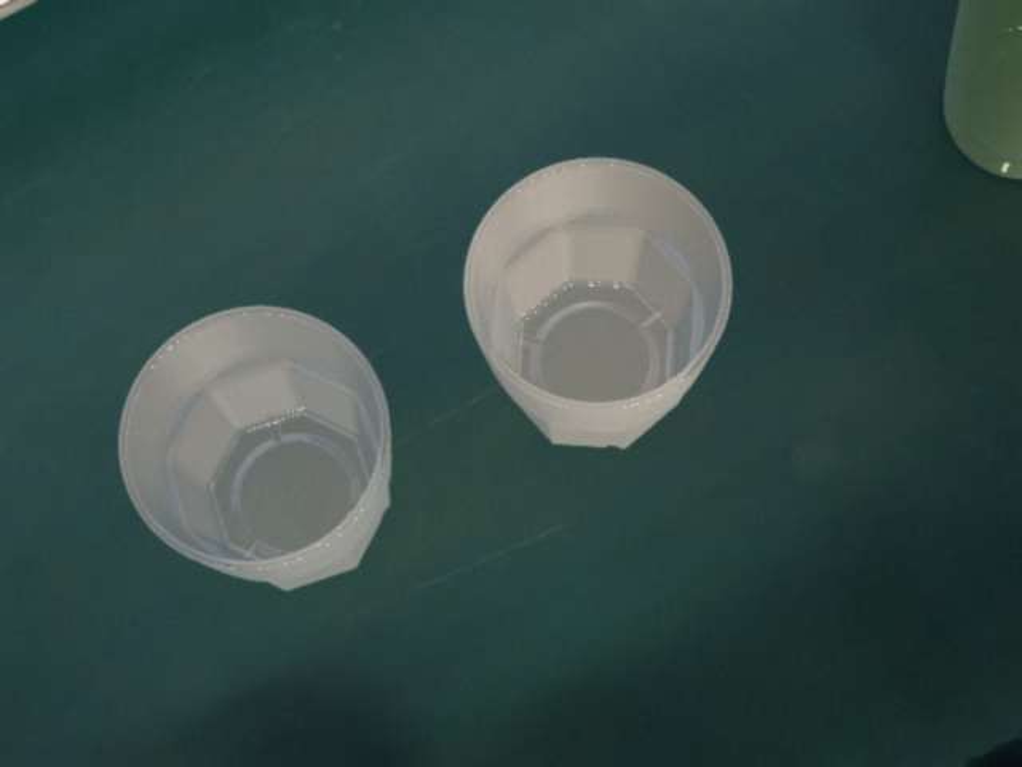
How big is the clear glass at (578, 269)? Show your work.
Actual span ≈ 8.6 cm
Edges: (509, 190), (686, 392)
Apparent span = √((686 − 509)² + (392 − 190)²) = 269 px
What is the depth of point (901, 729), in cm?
62.3
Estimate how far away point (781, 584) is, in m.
0.638
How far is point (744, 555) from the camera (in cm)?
64.1
